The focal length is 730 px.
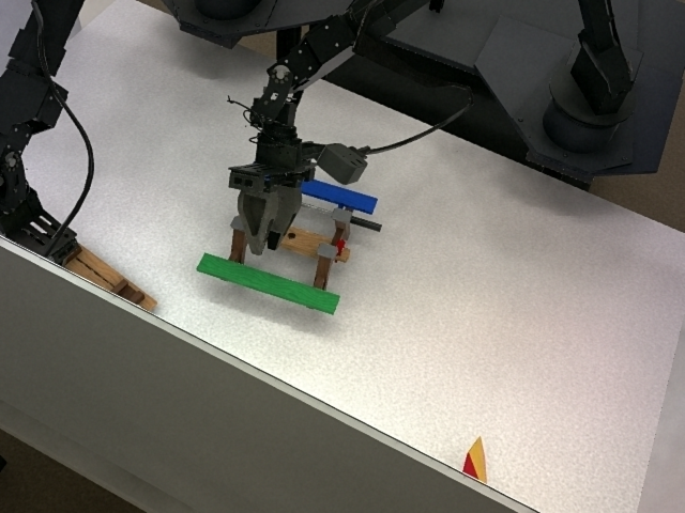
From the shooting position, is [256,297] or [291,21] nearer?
[256,297]

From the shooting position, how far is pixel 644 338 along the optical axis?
3.333ft

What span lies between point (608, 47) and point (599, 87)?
0.219ft

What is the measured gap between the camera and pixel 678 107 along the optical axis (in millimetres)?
2384

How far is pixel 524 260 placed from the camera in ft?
3.53

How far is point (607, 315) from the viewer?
1.03 meters

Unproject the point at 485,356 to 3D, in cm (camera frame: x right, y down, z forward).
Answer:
(19.2, 13.5, 98.0)

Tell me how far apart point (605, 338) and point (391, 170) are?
1.333ft

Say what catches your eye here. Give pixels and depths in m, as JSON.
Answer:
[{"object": "bench", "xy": [269, 281], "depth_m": 0.951}, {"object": "trestle", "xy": [328, 251], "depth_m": 0.948}]

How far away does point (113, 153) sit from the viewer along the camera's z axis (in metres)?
1.13

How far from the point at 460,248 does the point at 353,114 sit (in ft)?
1.00

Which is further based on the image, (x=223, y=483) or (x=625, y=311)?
(x=625, y=311)

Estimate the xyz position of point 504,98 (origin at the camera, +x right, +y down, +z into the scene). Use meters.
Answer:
(0.248, -0.242, 1.117)

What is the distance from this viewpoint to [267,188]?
864mm

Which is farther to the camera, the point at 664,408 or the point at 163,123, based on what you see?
the point at 163,123

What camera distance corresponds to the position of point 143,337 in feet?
1.59

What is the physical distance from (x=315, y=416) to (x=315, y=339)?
52.9cm

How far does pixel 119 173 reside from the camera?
1.11 m
